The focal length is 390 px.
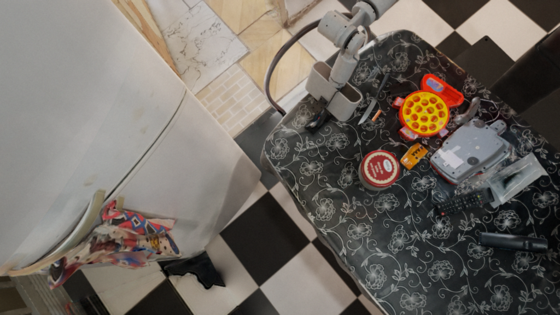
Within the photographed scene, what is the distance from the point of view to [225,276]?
6.187 ft

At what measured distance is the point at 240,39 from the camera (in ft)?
7.100

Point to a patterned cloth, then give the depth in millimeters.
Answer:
(113, 238), 878 millimeters

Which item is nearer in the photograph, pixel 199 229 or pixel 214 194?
pixel 214 194

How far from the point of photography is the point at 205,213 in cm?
147.5

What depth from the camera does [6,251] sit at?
704mm

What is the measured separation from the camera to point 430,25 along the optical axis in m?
2.088

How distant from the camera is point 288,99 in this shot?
2063mm

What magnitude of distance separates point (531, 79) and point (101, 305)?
204.6 cm

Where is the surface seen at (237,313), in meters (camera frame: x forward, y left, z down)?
(1.841, 0.204, 0.740)

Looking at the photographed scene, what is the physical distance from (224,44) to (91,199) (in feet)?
5.111

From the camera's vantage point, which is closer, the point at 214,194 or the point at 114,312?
the point at 214,194

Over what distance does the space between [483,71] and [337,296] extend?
1.216m

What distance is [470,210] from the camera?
1.123 meters

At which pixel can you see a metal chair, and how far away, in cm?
(304, 29), 110.5 cm

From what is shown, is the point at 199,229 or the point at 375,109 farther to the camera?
the point at 199,229

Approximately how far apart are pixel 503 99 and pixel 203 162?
3.493ft

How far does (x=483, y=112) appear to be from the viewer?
1186 mm

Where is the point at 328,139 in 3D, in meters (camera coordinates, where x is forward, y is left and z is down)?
(1.213, -0.152, -0.057)

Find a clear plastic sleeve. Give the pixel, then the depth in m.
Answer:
[507,175], 1.129 m
